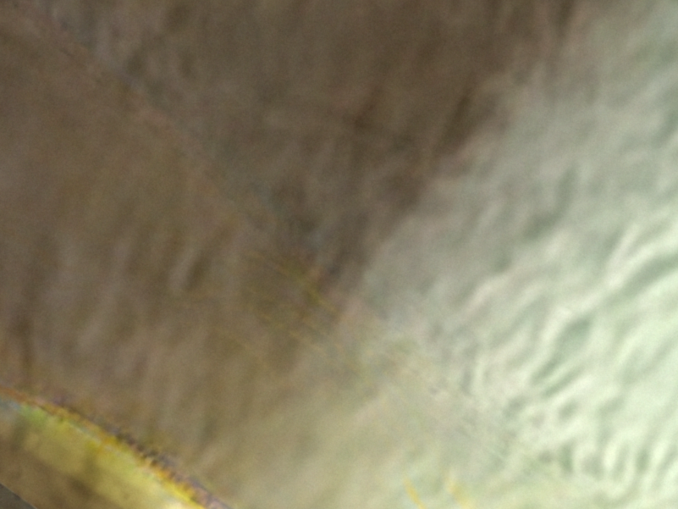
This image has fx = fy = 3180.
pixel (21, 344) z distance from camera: 839 millimetres
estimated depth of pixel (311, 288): 847 millimetres
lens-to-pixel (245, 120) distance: 870 millimetres
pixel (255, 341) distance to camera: 841 millimetres
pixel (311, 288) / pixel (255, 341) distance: 21 millimetres
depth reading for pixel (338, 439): 829 millimetres
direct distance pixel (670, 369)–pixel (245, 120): 135 millimetres
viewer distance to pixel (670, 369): 835 millimetres
